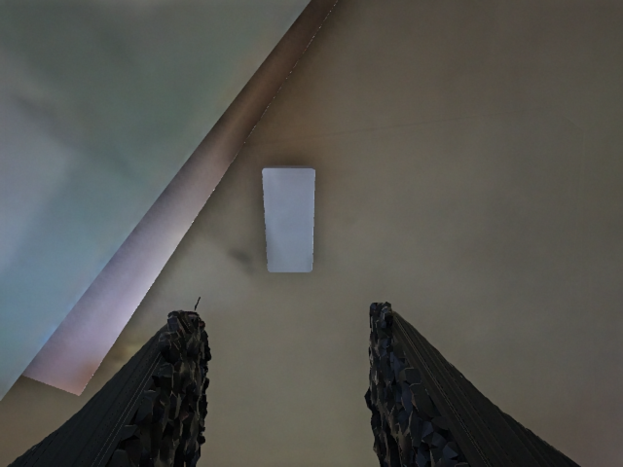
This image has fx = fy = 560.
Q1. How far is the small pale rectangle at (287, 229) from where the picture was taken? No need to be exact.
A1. 14 cm

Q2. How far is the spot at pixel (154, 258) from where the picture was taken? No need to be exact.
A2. 14 cm

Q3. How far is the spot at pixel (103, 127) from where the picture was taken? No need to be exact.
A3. 11 cm

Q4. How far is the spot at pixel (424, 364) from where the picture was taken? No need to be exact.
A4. 7 cm

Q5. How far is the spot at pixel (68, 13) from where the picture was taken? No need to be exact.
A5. 10 cm

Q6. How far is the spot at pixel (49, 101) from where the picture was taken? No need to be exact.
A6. 11 cm

